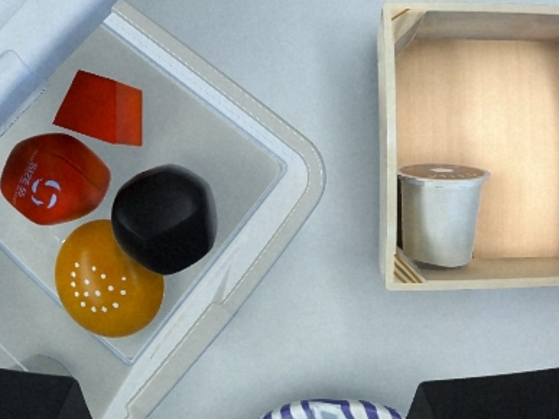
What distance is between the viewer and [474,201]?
0.26 meters

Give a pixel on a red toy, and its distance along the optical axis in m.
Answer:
[71, 179], 0.286 m

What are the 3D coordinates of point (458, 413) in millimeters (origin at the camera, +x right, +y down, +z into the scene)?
(16, 18, 45)

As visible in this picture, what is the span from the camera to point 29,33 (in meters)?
0.19

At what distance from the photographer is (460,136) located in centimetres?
29.6

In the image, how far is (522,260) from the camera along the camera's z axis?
28.6 centimetres

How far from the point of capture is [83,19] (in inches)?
7.61

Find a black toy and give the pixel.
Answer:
(166, 202)

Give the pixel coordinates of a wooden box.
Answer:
(532, 113)

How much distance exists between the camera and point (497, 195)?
29.6cm

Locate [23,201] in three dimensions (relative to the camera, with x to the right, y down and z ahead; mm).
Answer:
(-140, -3, 285)

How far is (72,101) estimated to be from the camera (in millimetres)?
283

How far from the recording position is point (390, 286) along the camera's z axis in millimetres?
248
